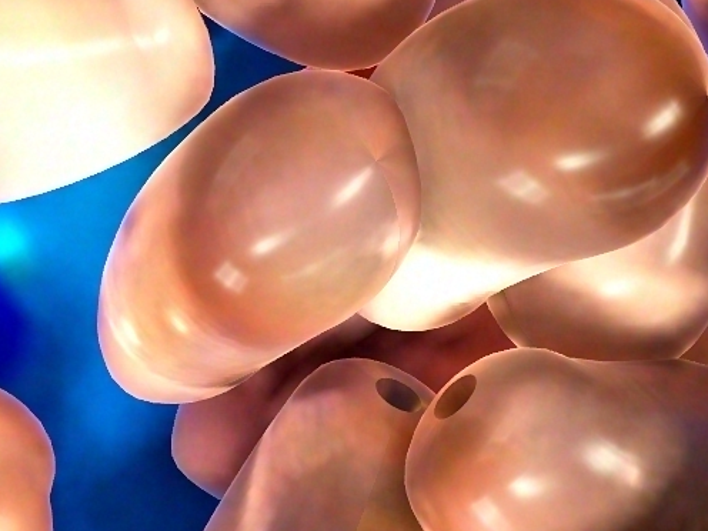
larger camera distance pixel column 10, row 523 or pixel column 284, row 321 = pixel column 10, row 523
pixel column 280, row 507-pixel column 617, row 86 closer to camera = pixel column 617, row 86
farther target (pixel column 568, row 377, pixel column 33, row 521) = pixel column 33, row 521
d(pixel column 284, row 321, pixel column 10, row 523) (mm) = 98
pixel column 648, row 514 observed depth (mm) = 260
